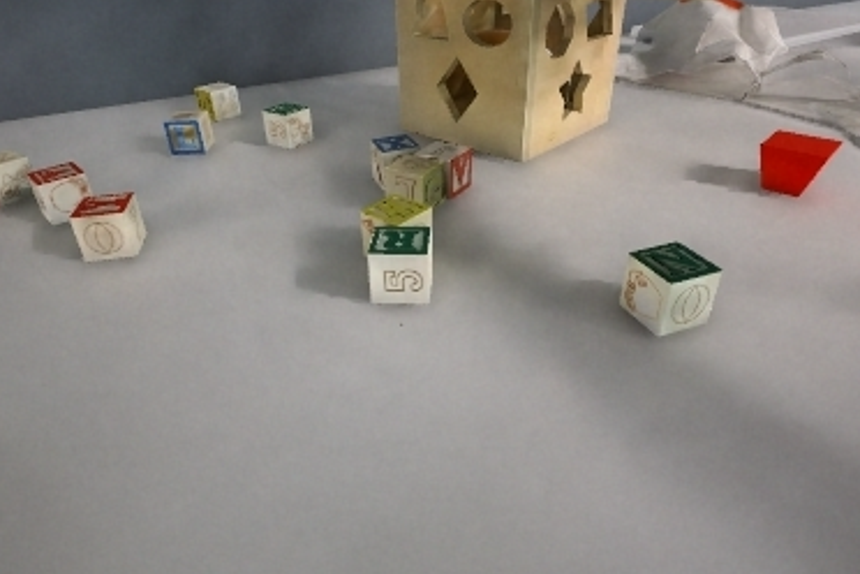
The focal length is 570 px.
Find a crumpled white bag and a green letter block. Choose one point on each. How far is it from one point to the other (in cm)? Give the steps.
Crumpled white bag: pixel (697, 56), depth ≈ 61.3 cm
Green letter block: pixel (389, 255), depth ≈ 27.9 cm
Gap in the image plane ≈ 38.9 cm
Depth gap = 61.3 − 27.9 = 33.4 cm
Total distance = √(gap in the image plane² + depth gap²) = √(38.9² + 33.4²) = 51.3 cm
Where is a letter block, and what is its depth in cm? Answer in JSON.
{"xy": [218, 93], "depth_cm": 56.8}
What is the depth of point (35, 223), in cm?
39.1
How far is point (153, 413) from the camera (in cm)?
23.5
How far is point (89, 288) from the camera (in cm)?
31.8
